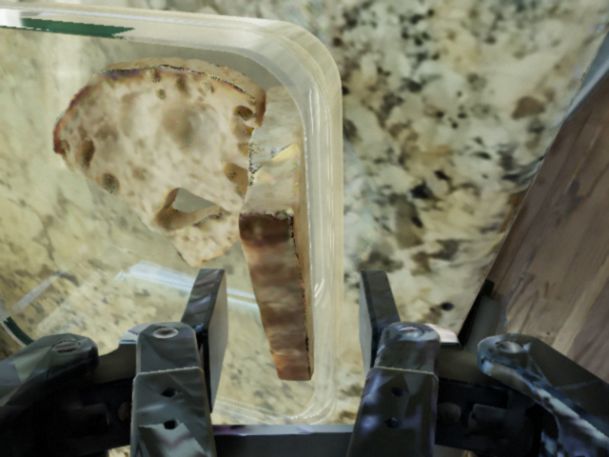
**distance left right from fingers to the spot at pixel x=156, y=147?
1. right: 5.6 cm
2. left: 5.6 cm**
2

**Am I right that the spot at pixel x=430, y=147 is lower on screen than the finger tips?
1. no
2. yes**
1

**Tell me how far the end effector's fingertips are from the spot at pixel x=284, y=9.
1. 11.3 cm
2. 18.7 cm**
1

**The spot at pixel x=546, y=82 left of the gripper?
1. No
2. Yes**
1

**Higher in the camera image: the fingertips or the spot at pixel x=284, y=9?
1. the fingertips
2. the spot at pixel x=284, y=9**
2

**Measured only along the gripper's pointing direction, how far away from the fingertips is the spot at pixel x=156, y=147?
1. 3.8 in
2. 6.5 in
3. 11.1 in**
1

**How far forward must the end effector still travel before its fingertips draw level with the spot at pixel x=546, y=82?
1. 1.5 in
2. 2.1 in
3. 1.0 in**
2

